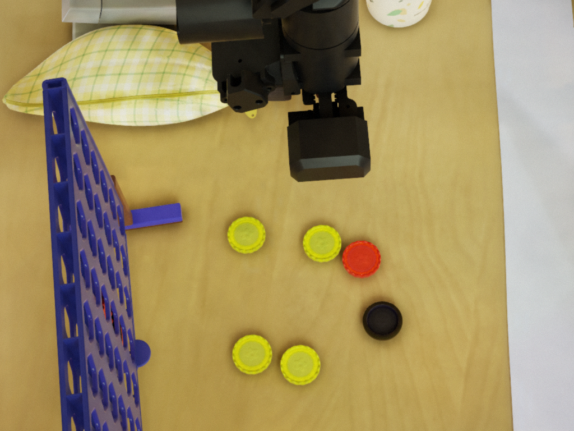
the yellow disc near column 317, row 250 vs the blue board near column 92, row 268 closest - The blue board.
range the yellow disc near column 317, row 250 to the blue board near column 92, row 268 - 25 cm.
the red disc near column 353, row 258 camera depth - 96 cm.
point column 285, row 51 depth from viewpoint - 85 cm.
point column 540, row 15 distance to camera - 105 cm.
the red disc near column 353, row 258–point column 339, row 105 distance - 14 cm.
